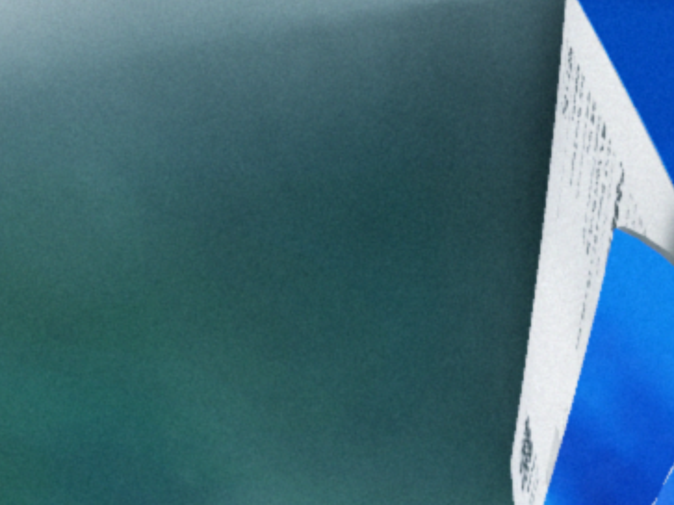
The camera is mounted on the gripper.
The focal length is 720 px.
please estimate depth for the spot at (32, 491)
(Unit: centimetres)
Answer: around 29.9 centimetres
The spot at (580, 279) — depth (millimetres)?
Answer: around 139 millimetres
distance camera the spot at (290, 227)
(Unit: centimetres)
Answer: around 18.8 centimetres
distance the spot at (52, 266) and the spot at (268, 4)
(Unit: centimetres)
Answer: around 10.8 centimetres
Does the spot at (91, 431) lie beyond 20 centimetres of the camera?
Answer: yes
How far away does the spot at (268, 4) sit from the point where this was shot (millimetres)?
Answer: around 150 millimetres
